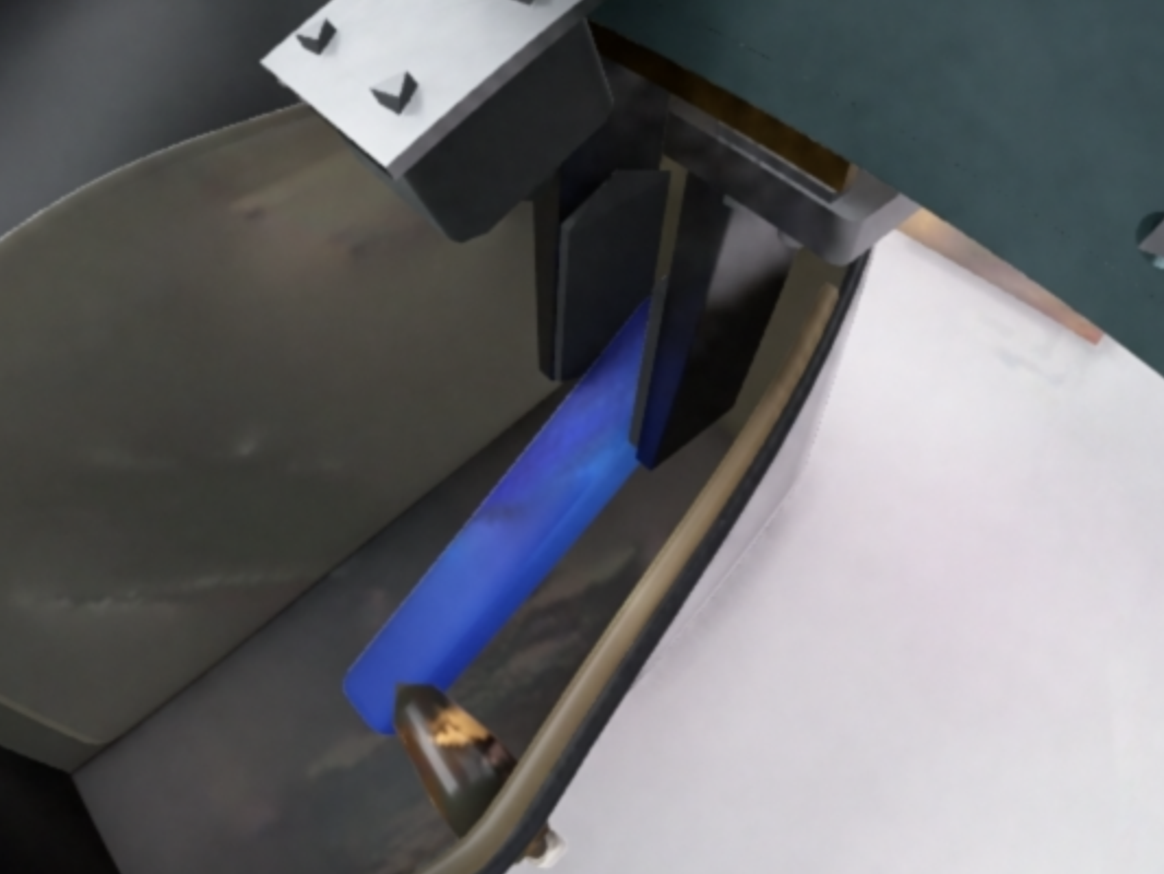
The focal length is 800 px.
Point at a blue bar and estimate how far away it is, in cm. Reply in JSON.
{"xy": [529, 547], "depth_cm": 15.5}
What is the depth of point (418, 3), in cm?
7.4
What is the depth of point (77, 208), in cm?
11.6
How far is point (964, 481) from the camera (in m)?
0.247
